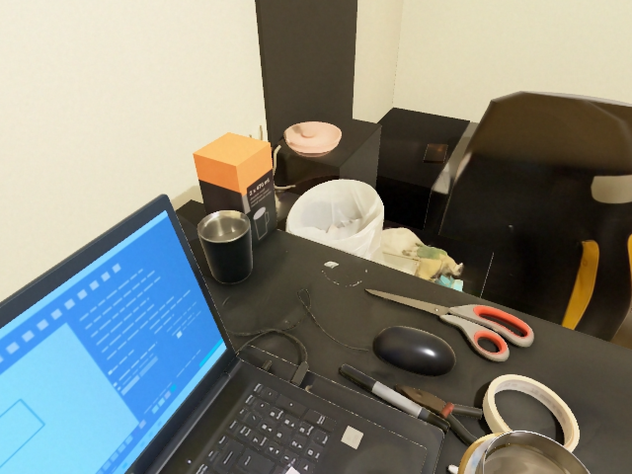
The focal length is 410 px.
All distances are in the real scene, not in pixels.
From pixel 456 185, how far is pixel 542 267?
363mm

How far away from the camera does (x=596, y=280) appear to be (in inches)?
47.58

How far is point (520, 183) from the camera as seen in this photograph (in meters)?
1.22

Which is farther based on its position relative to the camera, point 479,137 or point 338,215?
point 479,137

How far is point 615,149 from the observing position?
1.10 metres

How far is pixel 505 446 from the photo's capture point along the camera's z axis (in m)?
0.25

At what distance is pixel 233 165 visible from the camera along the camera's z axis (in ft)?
1.97

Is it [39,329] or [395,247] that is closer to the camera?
[39,329]

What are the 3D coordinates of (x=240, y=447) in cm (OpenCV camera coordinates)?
(-7.7, 21.5, 41.5)

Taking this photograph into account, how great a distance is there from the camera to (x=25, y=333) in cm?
28.4

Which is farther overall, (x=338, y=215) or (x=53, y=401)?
(x=338, y=215)

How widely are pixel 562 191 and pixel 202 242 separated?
1.05 metres

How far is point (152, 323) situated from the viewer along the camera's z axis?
1.248 feet

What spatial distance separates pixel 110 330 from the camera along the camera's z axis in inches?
13.48

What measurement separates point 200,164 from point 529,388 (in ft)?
1.79

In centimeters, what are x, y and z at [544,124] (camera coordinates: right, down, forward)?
(64.5, -31.6, 114.9)

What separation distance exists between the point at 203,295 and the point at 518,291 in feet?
3.89
